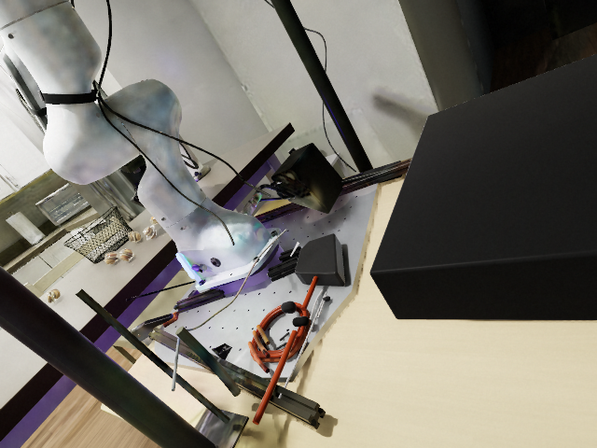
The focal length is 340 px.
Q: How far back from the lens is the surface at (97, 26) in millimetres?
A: 1421
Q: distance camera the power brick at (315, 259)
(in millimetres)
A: 578
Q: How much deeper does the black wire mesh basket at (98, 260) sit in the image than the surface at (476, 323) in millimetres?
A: 735
